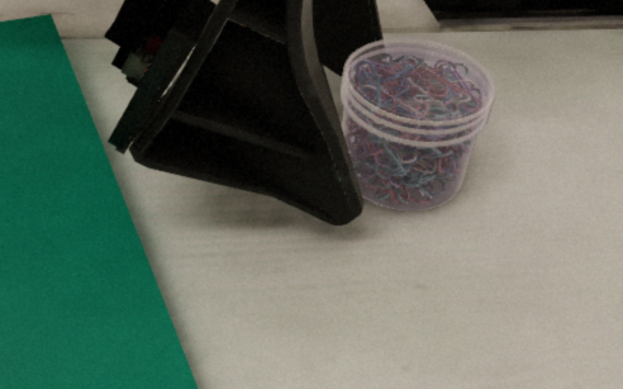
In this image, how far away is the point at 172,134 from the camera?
0.747ft

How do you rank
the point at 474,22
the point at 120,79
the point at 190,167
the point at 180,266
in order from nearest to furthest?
the point at 190,167, the point at 180,266, the point at 120,79, the point at 474,22

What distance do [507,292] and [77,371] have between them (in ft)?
0.469

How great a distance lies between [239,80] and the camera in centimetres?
21.3

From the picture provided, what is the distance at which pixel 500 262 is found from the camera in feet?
0.843

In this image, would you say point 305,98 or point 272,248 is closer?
point 305,98

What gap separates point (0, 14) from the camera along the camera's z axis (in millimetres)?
359

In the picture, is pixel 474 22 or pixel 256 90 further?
pixel 474 22

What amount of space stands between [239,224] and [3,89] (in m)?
0.116

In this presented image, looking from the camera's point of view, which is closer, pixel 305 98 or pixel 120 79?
pixel 305 98

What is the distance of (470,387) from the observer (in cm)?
21.8

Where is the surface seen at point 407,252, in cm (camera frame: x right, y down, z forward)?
(3.5, 2.1, 25.7)

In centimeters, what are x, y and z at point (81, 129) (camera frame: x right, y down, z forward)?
(-8.9, -2.5, 27.5)

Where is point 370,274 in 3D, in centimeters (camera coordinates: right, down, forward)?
(2.1, 2.8, 24.8)

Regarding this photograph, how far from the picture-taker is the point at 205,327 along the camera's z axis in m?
0.227

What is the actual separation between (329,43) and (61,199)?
130mm

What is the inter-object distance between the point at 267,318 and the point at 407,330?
0.046 m

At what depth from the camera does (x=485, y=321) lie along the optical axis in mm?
237

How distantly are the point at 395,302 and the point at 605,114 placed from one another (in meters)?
0.160

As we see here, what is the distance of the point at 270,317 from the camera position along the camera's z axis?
0.759ft

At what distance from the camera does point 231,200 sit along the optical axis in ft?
0.888

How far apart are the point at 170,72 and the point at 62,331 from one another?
8.5 centimetres

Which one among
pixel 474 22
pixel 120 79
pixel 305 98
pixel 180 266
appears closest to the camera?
pixel 305 98
